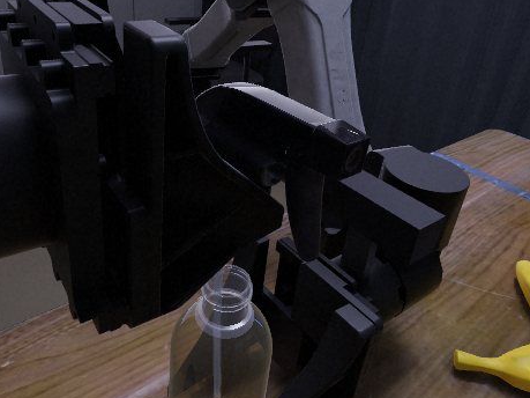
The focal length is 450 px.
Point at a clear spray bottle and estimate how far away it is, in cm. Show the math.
Position in the image: (224, 368)
Edges: (169, 365), (267, 377)
Apparent size = √((267 − 169)² + (377 − 365)²) = 99 px
Real size ≈ 5.4 cm
Depth = focal length × real size / apparent size = 450 × 5.4 / 99 = 24.5 cm
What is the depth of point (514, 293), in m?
0.443
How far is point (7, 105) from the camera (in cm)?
12.6
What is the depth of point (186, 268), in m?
0.179
